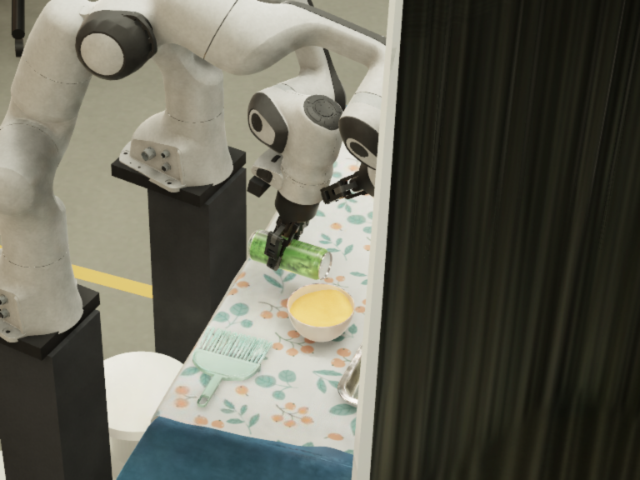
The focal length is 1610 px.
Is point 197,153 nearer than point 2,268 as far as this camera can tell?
No

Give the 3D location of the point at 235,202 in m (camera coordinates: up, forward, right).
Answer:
(0.073, 3.172, -0.167)

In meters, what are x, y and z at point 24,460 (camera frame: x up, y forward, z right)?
(-0.402, 2.932, -0.538)

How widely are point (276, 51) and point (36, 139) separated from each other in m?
0.453

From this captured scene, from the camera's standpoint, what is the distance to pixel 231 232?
125.93 inches

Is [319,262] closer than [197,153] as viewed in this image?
Yes

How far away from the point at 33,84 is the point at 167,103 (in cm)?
59.8

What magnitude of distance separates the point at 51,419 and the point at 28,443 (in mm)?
106

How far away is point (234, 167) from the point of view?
10.304 feet

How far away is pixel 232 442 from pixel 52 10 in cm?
73.6

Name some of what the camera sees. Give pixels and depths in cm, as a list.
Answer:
- mint green brush [228,363]: 270.2 cm
- green can [301,262]: 279.4 cm
- bowl [335,314]: 275.9 cm

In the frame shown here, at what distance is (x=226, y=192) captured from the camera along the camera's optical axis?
3.120 meters

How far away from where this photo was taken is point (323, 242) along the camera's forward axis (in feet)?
9.796

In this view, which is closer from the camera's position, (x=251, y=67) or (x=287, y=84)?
(x=251, y=67)

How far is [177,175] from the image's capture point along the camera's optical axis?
3.068 m

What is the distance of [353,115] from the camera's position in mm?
2299

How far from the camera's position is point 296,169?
2.662m

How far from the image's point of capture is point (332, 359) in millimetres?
2731
